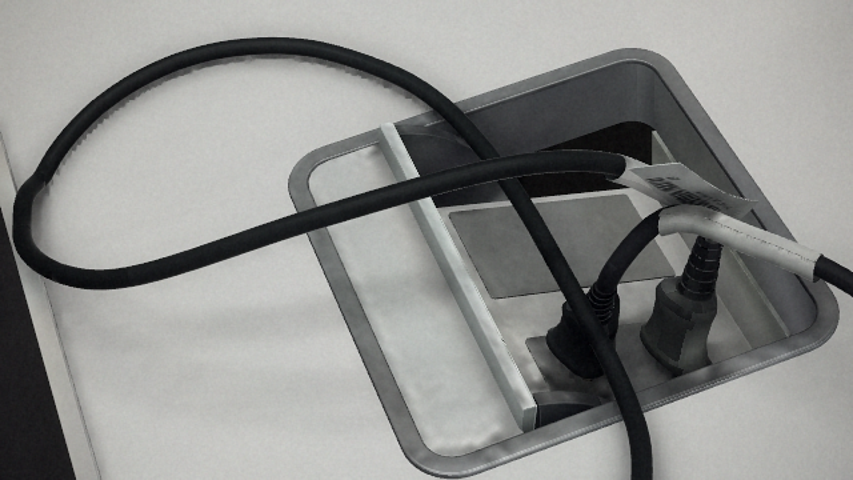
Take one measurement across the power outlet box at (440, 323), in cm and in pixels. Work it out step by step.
Real span ≈ 4.0 cm
Edge pixels: (381, 350), (485, 303)
Span in the image = sqrt((485 - 381)^2 + (350 - 303)^2) = 114 px
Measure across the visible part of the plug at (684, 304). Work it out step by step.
Real span ≈ 2.2 cm
Edge pixels: (656, 299), (716, 311)
Span in the image = sqrt((716 - 656)^2 + (311 - 299)^2) = 61 px
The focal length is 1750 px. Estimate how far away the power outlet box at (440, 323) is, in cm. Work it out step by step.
Distance from the camera = focal length * real span / span in the image = 1750 * 4.0 / 114 = 61.4 cm
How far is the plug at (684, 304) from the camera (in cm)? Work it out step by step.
Distance from the camera = focal length * real span / span in the image = 1750 * 2.2 / 61 = 63.1 cm
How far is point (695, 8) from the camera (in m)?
0.703
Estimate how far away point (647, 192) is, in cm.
57.1
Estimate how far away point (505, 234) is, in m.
0.681
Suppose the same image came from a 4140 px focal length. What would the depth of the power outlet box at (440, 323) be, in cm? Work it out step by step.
Distance from the camera = focal length * real span / span in the image = 4140 * 4.0 / 114 = 145.3 cm
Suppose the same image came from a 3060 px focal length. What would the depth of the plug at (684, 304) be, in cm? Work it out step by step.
Distance from the camera = focal length * real span / span in the image = 3060 * 2.2 / 61 = 110.4 cm
